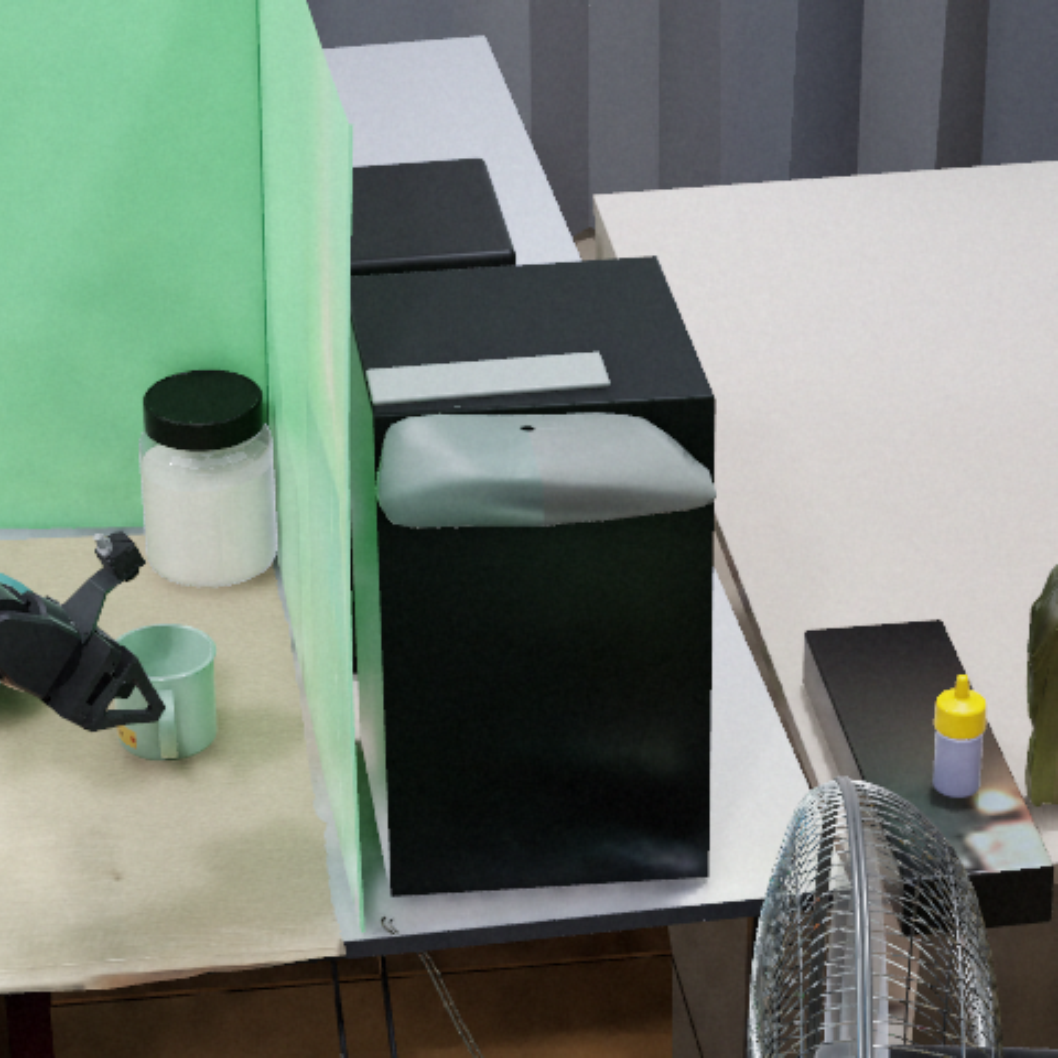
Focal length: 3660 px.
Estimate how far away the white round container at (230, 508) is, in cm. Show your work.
Physical span ~ 11.6 cm
Edge pixels: (143, 510), (275, 503)
Span in the image = sqrt((275 - 143)**2 + (510 - 503)**2) = 132 px
Distance from the camera = focal length * physical span / span in the image = 3660 * 11.6 / 132 = 321.6 cm
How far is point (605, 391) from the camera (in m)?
2.62
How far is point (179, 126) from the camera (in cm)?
314.3
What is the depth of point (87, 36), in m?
3.11
